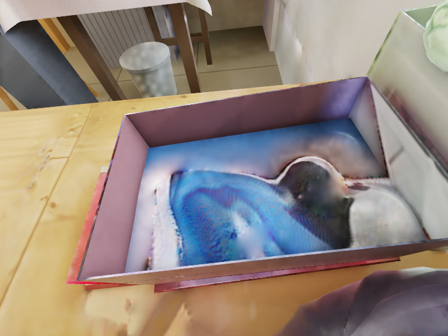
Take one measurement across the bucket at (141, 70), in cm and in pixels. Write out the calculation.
Real size: about 23.6 cm
Opposite edges: (128, 74), (171, 66)
Size in pixels = sqrt((171 - 128)^2 + (74 - 66)^2) = 44 px
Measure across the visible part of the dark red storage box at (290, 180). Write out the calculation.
Real size: about 32.4 cm
Opposite edges: (98, 205), (437, 161)
Size in pixels = sqrt((437 - 98)^2 + (205 - 161)^2) = 342 px
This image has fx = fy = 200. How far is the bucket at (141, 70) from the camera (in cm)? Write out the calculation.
Distance = focal length * real size / size in pixels = 200 * 23.6 / 44 = 107.3 cm
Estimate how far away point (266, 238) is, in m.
0.207
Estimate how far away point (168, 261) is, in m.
0.211
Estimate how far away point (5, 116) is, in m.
0.589
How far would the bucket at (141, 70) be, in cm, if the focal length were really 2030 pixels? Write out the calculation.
Distance = focal length * real size / size in pixels = 2030 * 23.6 / 44 = 1088.8 cm
